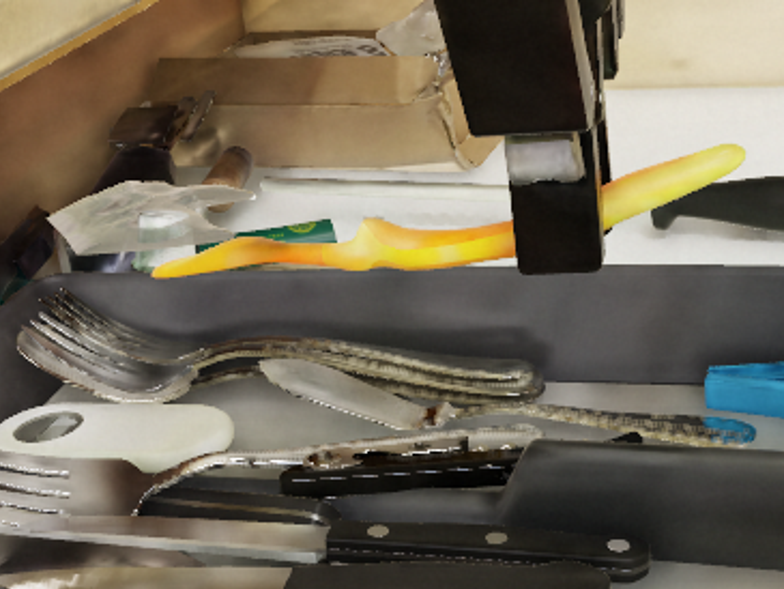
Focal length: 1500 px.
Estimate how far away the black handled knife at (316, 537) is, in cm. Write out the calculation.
Actual size ≈ 20.5 cm
Opposite edges: (45, 520), (650, 560)
Size in pixels = sqrt((650 - 45)^2 + (560 - 520)^2) = 606 px
Distance from the camera = focal length * actual size / size in pixels = 1500 * 20.5 / 606 = 50.7 cm
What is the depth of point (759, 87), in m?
0.914
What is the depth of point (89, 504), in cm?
53.6
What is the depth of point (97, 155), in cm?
87.1
